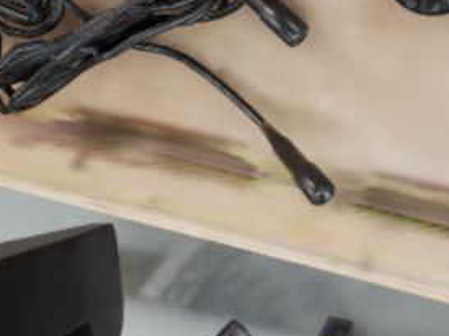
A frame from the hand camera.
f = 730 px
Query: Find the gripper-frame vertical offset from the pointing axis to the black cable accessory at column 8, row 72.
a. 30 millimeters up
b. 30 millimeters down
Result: b
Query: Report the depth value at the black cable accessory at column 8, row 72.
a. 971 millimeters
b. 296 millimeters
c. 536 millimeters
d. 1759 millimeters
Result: b
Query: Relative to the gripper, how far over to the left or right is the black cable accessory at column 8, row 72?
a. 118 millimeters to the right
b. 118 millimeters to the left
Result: b
